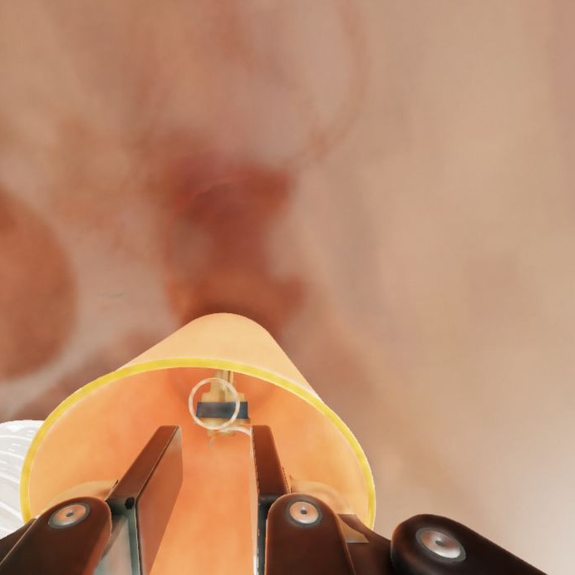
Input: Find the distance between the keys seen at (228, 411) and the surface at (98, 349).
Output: About 2.8 inches.
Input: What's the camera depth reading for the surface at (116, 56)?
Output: About 4.4 inches.
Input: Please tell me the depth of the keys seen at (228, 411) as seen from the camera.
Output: About 4.5 inches.
